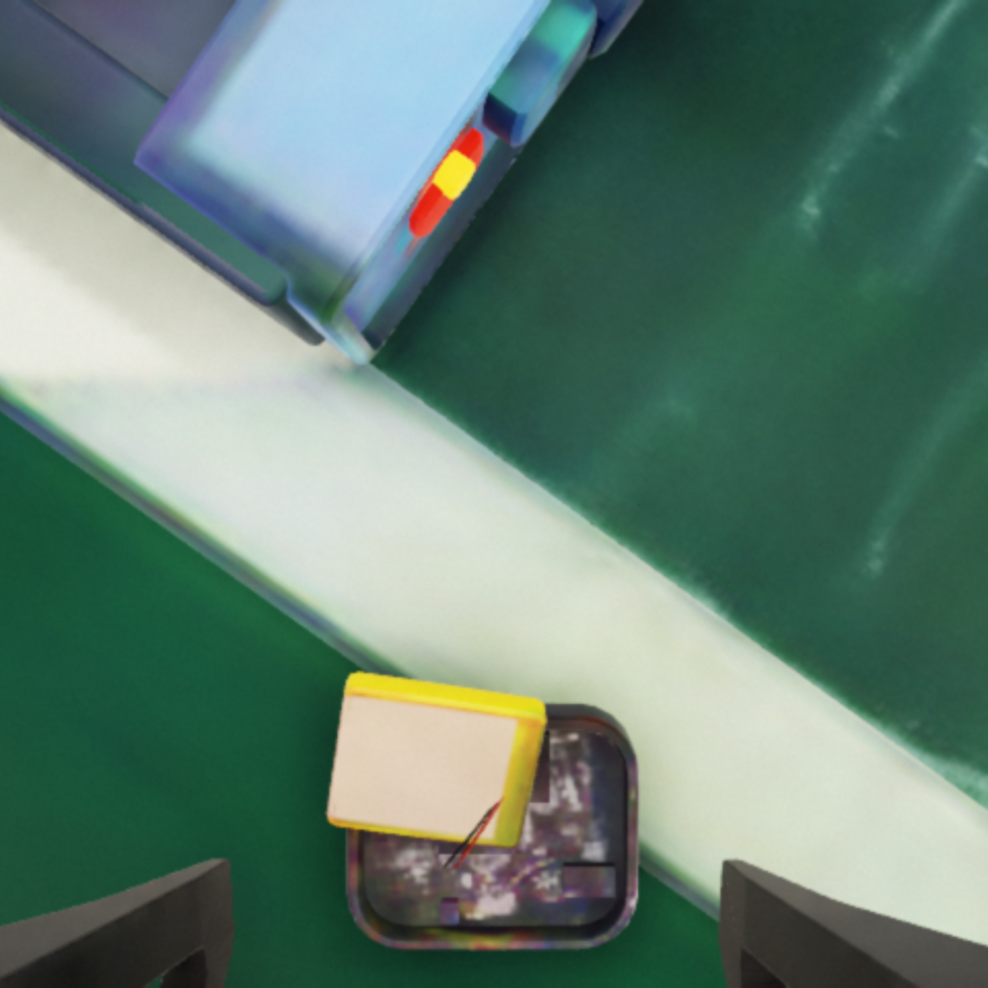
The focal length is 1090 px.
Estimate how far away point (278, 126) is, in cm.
13.6
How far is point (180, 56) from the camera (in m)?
0.14
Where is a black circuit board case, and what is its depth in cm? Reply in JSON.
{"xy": [453, 824], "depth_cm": 18.4}
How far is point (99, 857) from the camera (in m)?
0.20
